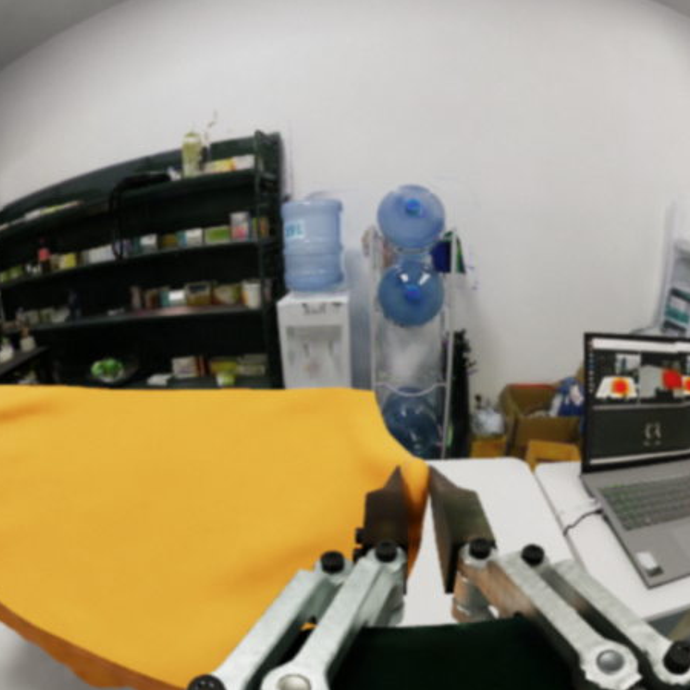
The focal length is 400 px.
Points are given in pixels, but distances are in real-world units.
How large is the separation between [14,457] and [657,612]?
0.656 m

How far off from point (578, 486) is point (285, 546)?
0.595 meters

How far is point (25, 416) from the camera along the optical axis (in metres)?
0.222

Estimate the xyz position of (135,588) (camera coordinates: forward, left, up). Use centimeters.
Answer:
(13.6, 9.7, -10.4)

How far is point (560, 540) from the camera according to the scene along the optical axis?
0.445 metres

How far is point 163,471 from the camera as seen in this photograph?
18.3 centimetres

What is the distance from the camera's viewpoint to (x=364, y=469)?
17.0cm

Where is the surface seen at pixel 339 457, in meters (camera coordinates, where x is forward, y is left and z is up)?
(0.181, 0.003, -0.053)

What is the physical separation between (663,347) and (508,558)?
726 mm

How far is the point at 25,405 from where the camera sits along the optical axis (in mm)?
224

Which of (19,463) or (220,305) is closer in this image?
(19,463)

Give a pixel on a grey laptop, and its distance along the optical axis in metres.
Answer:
(650, 459), 0.545 metres

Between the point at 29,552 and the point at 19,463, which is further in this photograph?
the point at 19,463

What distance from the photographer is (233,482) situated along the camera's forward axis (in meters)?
0.177

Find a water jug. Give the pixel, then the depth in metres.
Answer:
[414, 227], 1.441 metres

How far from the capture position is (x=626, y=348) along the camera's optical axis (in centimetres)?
56.0

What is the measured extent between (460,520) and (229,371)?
6.216 feet

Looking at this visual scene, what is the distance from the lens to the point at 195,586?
0.138 m

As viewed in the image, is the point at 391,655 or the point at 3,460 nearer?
the point at 391,655
